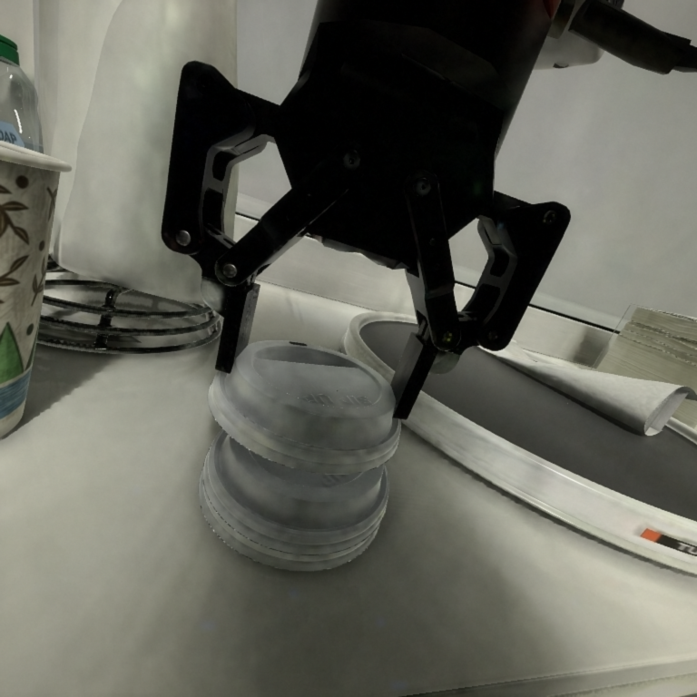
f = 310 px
- distance camera the white paper towel at (659, 400)
[a] 466mm
[b] 320mm
[c] 220mm
[d] 151mm
- [b]
- distance camera the surface at (322, 407)
[a] 116mm
[b] 15mm
[c] 58mm
[d] 29mm
- [a]
- distance camera the black wire paper towel holder at (111, 310)
[a] 360mm
[b] 210mm
- [b]
- distance camera the napkin box at (630, 327)
[a] 431mm
[b] 673mm
- [b]
- distance camera the white lid at (290, 399)
[a] 114mm
[b] 382mm
[c] 208mm
[d] 700mm
- [a]
